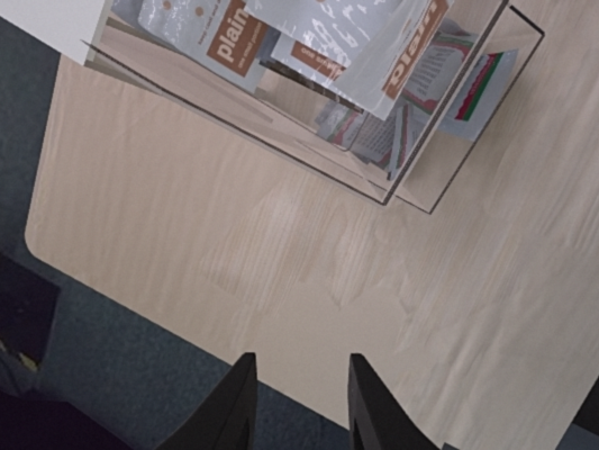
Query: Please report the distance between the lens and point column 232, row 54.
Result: Roughly 23.5 centimeters.
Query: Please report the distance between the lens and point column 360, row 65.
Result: Roughly 15.0 centimeters.
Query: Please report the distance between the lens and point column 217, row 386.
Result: Roughly 8.4 centimeters.
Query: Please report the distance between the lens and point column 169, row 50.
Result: Roughly 25.1 centimeters.
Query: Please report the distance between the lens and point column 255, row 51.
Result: Roughly 24.1 centimeters.
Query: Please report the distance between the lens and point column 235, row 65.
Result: Roughly 24.0 centimeters.
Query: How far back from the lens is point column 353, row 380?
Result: The camera is 9.3 centimeters from point column 353, row 380.
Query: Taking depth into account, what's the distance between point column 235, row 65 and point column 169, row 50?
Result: About 4.5 centimeters apart.
